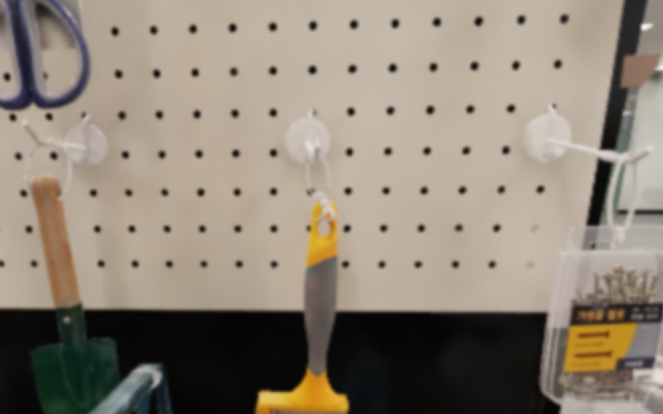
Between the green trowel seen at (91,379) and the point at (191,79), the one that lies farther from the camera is the point at (191,79).
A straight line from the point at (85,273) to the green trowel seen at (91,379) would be 0.100 m long.
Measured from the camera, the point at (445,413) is 0.533 m away.
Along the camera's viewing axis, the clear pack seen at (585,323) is 0.321 m out.
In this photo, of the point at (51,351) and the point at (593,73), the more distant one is the point at (593,73).
